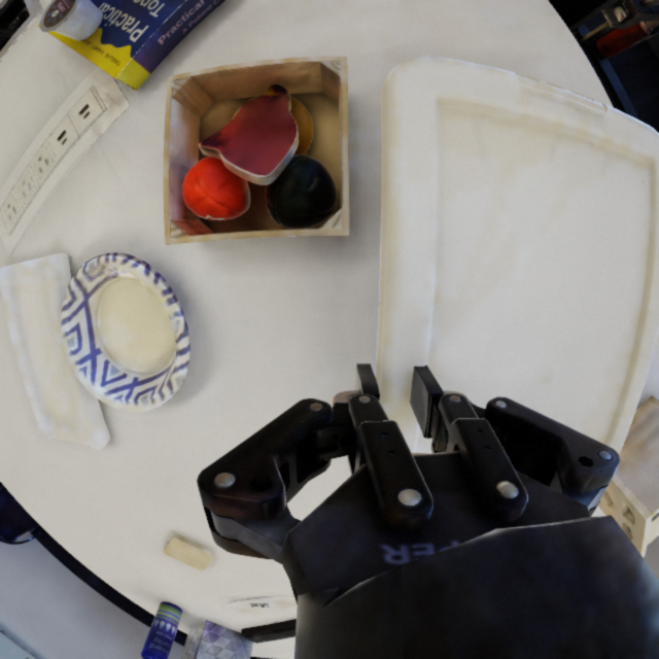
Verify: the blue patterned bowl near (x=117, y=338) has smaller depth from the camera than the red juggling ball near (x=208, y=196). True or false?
False.
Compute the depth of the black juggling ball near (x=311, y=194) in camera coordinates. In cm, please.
21.8 centimeters.
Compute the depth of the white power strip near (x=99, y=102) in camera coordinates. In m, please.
0.231 meters.
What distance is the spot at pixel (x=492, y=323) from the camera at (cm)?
16.3 centimeters.
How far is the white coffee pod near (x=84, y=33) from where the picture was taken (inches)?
6.5 inches.
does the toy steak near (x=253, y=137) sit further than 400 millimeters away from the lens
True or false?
False.
